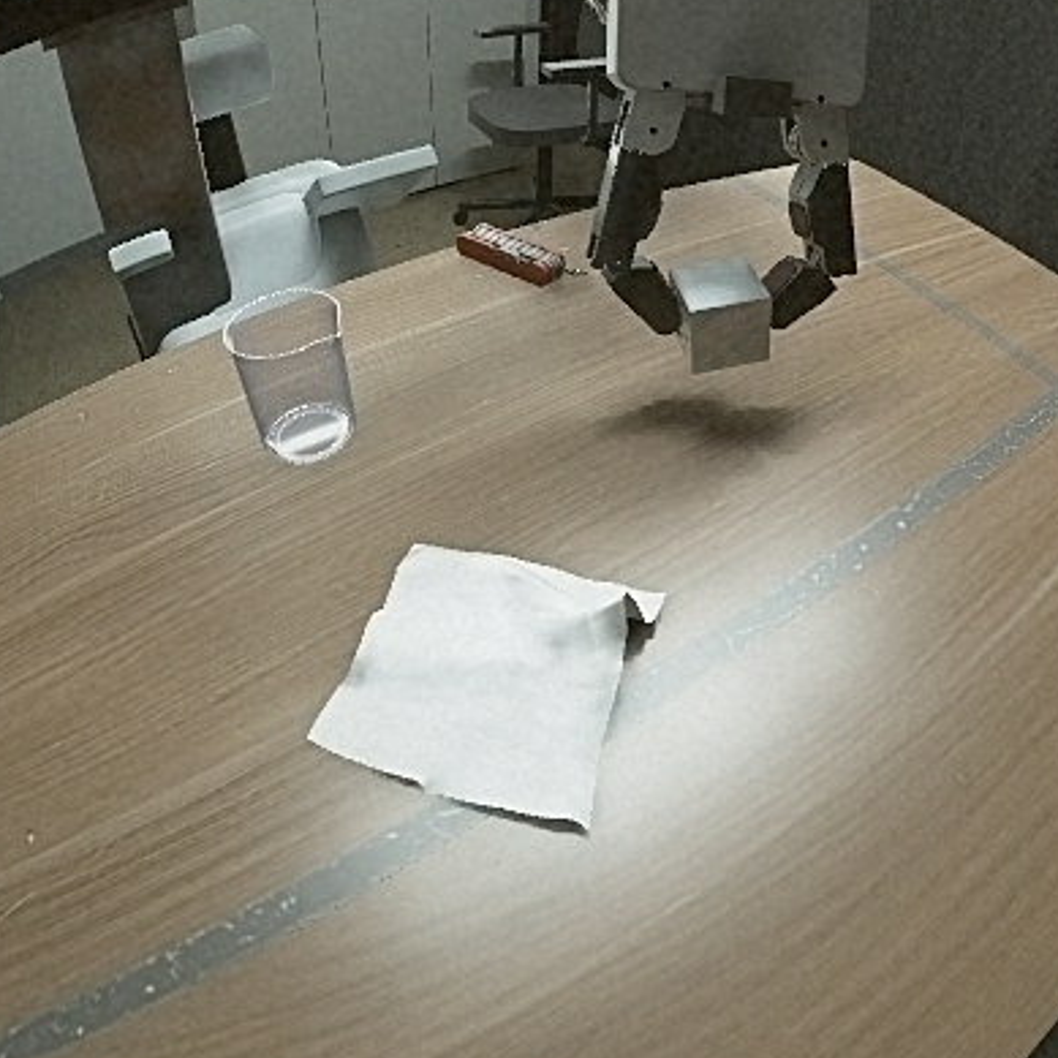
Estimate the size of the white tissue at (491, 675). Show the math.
Real size ≈ 13.1 cm
Endpoints: (364, 634), (608, 714)
Size in the image = √((608 − 364)² + (714 − 634)²) = 257 px
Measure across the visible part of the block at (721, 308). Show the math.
Real size ≈ 7.1 cm
Endpoints: (714, 261), (731, 366)
Size in the image = √((731 − 714)² + (366 − 261)²) = 106 px
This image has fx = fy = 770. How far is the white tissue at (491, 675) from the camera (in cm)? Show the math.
Depth = focal length × real size / size in the image = 770 × 13.1 / 257 = 39.2 cm
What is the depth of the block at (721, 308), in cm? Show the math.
Depth = focal length × real size / size in the image = 770 × 7.1 / 106 = 51.6 cm
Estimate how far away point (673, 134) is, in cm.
41.0
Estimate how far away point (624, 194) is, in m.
0.42
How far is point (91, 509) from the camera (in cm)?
44.5
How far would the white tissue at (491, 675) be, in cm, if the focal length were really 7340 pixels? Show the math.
Depth = focal length × real size / size in the image = 7340 × 13.1 / 257 = 374.1 cm
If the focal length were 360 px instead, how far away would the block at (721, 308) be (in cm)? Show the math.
Depth = focal length × real size / size in the image = 360 × 7.1 / 106 = 24.1 cm
